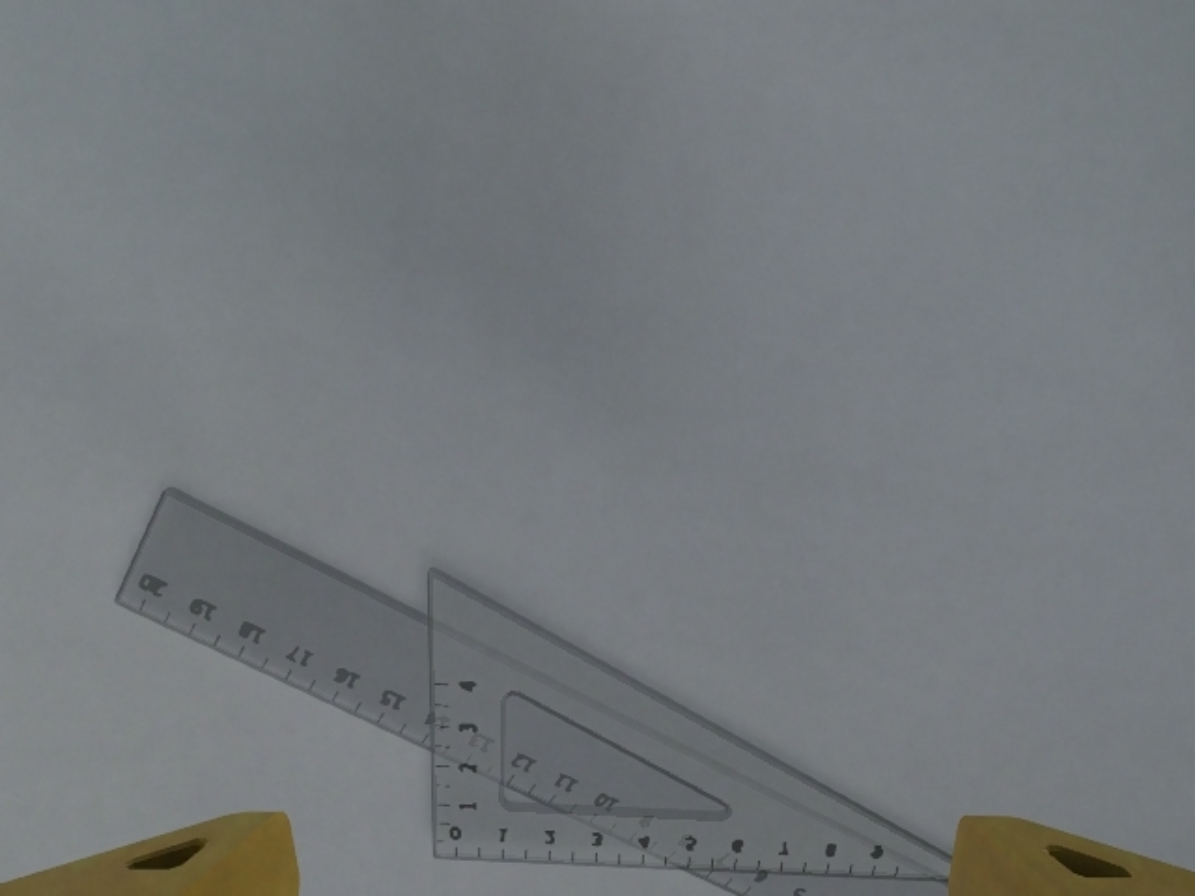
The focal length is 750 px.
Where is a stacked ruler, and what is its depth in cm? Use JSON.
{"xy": [378, 643], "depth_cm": 14.5}
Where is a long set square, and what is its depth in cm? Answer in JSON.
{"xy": [486, 631], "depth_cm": 14.2}
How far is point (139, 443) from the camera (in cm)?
13.4
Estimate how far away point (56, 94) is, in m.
0.115
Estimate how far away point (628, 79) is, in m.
0.114
